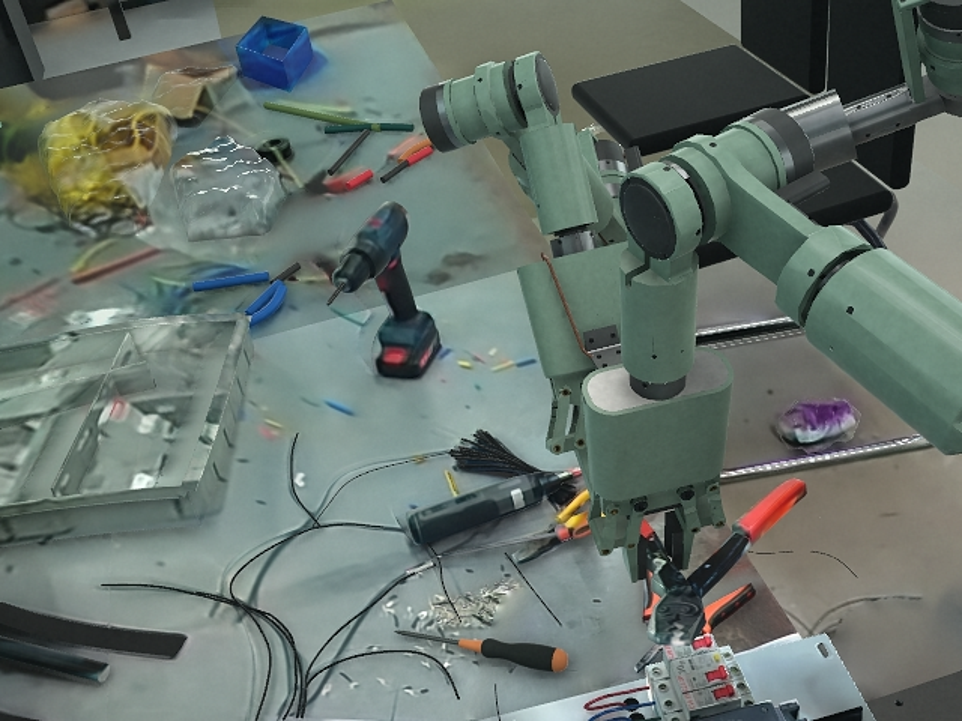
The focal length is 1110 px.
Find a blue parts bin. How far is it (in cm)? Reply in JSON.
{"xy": [281, 69], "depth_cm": 241.1}
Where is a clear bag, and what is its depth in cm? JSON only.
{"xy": [209, 193], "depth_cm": 196.5}
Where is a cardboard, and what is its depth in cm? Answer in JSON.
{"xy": [184, 102], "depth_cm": 241.3}
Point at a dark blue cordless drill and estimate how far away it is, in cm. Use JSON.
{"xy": [399, 347], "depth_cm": 149.1}
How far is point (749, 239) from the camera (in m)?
0.626
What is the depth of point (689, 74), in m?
2.580
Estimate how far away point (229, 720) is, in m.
1.087
